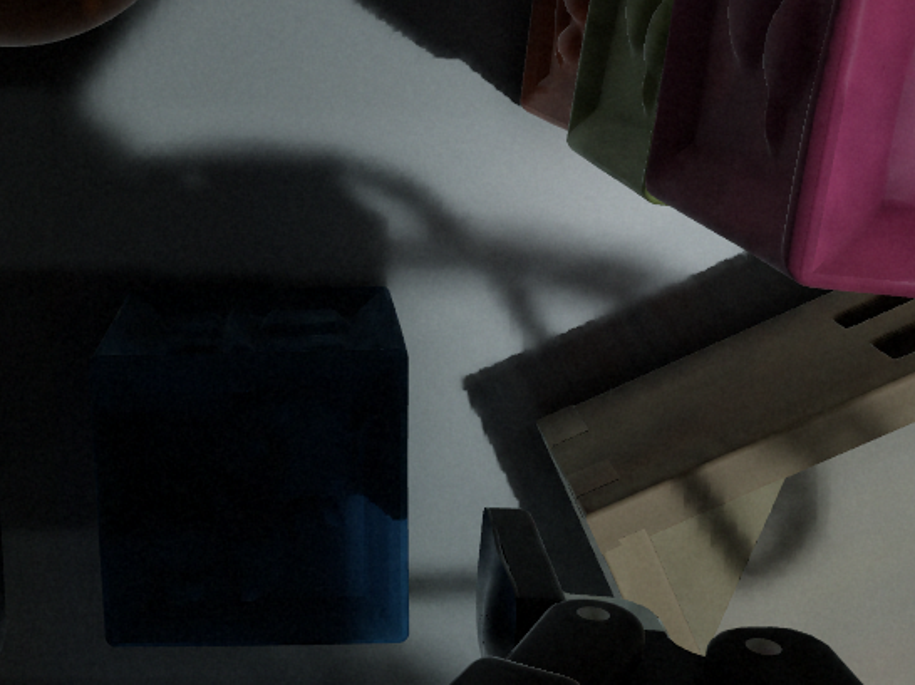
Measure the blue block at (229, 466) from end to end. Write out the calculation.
Physical span ≈ 5.3 cm
Edges: (94, 469), (407, 464)
Span in pixels = √((407 − 94)² + (469 − 464)²) = 313 px
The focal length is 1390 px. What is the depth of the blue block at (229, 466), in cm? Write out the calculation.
Distance = focal length × physical span ÷ span in pixels = 1390 × 5.3 ÷ 313 = 23.5 cm
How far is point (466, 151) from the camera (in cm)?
27.5
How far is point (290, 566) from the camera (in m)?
0.243
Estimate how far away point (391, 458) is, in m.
0.234
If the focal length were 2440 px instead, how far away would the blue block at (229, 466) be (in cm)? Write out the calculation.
Distance = focal length × physical span ÷ span in pixels = 2440 × 5.3 ÷ 313 = 41.3 cm
